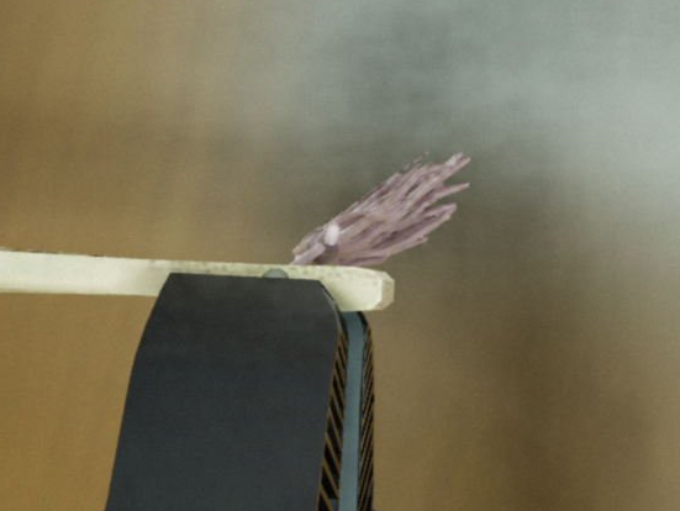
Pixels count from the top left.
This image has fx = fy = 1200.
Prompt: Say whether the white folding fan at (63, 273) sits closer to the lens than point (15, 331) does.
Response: Yes.

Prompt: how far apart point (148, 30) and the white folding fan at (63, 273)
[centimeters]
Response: 16.7 cm.

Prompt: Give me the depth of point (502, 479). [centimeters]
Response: 32.4 cm.

